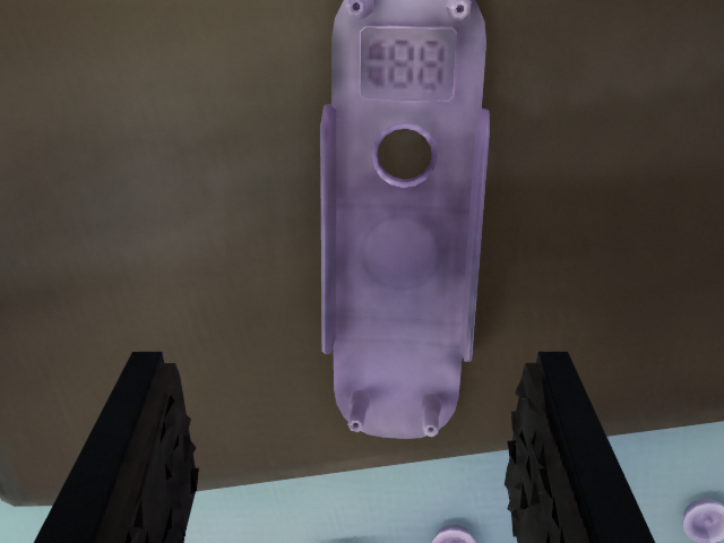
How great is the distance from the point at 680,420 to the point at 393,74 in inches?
3.82

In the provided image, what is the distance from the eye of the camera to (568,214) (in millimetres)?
145

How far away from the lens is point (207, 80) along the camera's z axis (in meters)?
0.142

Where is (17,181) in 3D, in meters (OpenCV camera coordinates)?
(-0.072, -0.019, 0.153)

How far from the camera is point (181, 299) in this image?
0.159m

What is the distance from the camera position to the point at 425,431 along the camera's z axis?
151mm

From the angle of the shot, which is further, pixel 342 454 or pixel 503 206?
pixel 342 454

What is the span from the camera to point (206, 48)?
139mm

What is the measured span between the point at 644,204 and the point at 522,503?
7.1cm

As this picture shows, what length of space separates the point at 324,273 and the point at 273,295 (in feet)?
0.060

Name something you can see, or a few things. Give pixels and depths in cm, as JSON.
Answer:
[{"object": "round plastic disc", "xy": [701, 513], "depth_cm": 17.2}]

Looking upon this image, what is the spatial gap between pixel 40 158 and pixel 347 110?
0.065 metres

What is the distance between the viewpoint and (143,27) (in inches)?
5.48

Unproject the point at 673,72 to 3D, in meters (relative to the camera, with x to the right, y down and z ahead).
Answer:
(0.057, -0.036, 0.133)

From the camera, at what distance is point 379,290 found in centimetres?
15.2

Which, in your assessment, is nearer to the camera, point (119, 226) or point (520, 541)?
point (520, 541)

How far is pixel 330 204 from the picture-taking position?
0.468ft

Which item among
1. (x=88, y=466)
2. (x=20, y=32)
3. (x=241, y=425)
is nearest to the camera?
(x=88, y=466)
